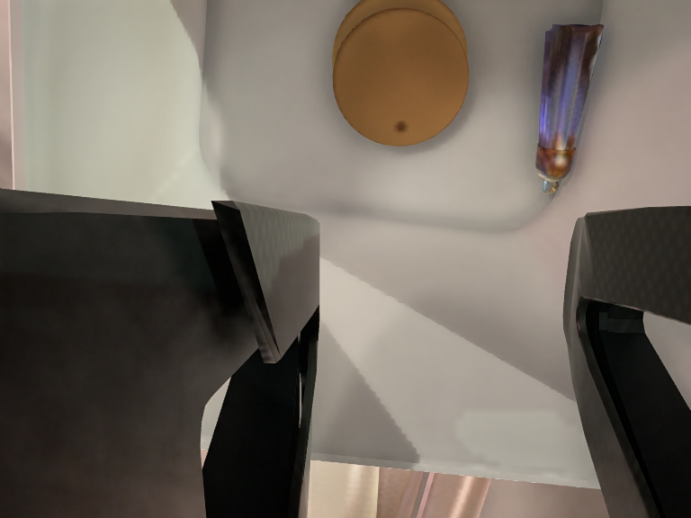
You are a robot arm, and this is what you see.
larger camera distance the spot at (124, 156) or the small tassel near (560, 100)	the small tassel near (560, 100)
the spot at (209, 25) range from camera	15 centimetres
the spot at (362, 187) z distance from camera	17 centimetres
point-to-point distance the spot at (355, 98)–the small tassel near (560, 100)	4 centimetres
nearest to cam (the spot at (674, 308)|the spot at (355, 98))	the spot at (674, 308)
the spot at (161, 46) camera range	13 centimetres
